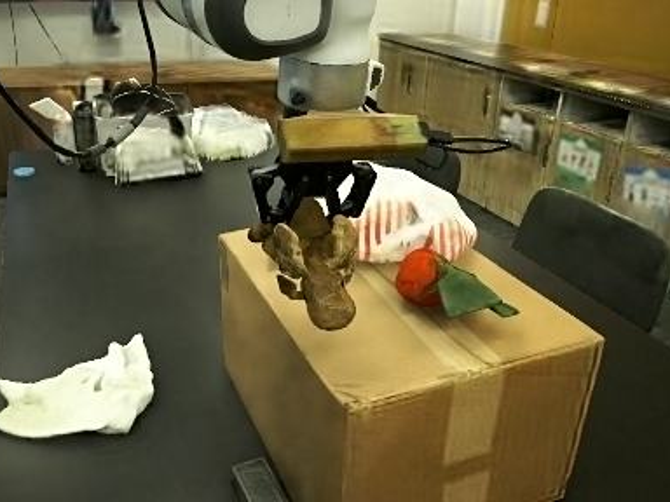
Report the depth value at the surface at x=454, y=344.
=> 75.3 centimeters
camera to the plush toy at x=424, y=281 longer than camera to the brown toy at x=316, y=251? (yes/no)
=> yes
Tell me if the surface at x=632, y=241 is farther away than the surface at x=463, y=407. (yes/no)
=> yes
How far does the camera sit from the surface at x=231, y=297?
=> 100.6 centimeters
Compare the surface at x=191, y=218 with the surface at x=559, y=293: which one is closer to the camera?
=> the surface at x=559, y=293
